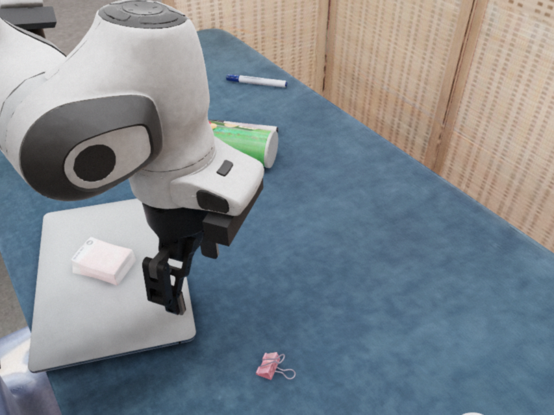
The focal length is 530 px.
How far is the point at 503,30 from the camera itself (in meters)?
1.129

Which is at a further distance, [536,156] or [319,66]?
[319,66]

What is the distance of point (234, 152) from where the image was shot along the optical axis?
51.3 centimetres

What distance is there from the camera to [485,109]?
48.97 inches

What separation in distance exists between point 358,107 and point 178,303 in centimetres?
119.6

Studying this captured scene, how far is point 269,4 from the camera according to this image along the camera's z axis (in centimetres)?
149.8

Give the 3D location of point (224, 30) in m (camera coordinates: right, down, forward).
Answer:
(-0.149, -0.502, 1.483)

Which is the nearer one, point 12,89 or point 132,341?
point 12,89

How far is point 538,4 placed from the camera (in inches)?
41.12

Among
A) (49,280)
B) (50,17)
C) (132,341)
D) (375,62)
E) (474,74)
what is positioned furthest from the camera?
(375,62)

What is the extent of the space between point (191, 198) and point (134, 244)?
1.171ft

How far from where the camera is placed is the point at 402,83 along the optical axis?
4.728 feet

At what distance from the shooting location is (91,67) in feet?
1.261

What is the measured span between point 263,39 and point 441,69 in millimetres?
536

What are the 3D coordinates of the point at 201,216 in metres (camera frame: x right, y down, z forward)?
(-0.077, 0.010, 0.528)

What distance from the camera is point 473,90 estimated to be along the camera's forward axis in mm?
1251

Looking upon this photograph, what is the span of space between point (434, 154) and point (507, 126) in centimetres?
24.2
